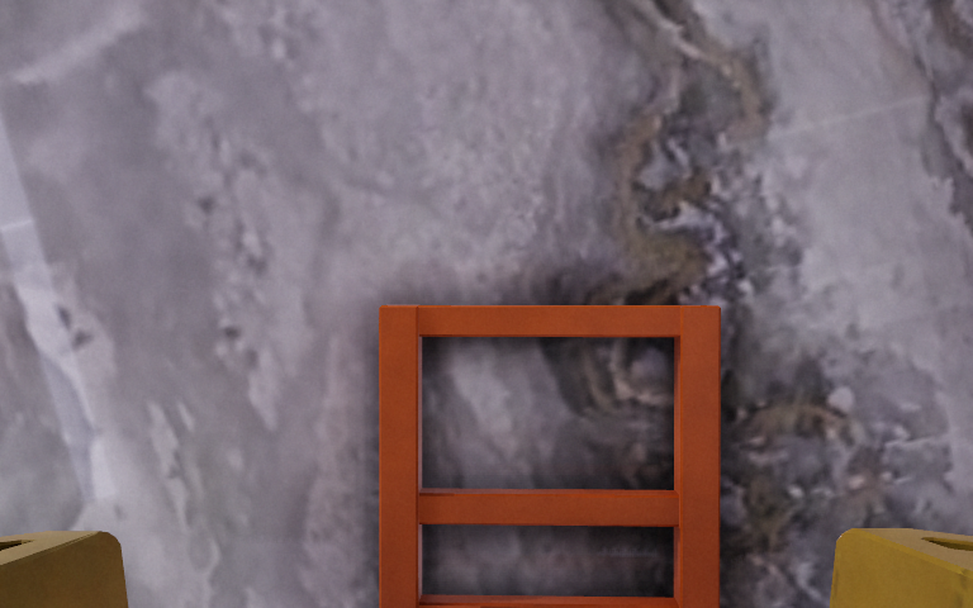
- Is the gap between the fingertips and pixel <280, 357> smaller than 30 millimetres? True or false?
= false
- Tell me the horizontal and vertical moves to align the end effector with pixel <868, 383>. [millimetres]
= 51 to the right and 11 up
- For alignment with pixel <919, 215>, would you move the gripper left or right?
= right
